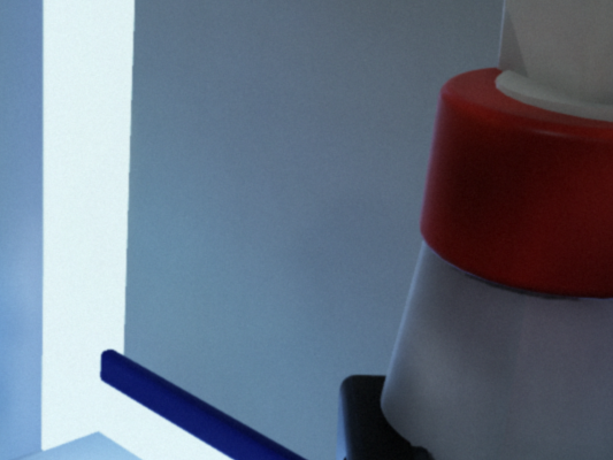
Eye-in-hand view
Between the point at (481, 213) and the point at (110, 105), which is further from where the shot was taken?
the point at (110, 105)
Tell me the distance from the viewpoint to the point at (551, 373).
around 13.6 cm
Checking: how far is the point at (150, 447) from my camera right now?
around 63.3 cm
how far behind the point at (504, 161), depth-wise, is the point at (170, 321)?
around 45.5 cm
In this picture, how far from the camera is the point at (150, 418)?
around 66.1 cm
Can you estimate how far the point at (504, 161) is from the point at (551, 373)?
around 2.3 cm
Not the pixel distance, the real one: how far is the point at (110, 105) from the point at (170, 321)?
around 10.1 cm
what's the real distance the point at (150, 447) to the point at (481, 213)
around 51.9 cm
